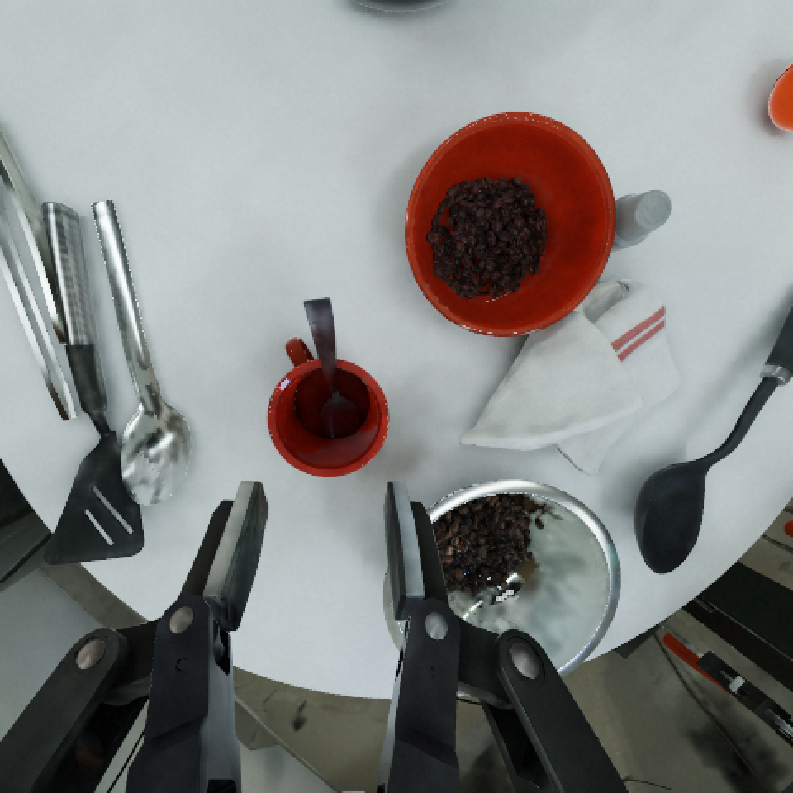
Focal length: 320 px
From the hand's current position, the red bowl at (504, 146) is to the right.
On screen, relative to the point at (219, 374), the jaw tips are lower.
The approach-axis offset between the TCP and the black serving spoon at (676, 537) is 8.5 cm.
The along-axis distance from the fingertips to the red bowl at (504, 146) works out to 25.4 cm.
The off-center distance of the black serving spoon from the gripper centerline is 33.5 cm right.
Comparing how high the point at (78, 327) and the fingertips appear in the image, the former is higher.
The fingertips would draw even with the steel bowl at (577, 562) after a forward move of 5.8 cm.
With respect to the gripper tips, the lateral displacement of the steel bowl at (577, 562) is 21.8 cm right.
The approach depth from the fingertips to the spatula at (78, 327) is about 18.6 cm.
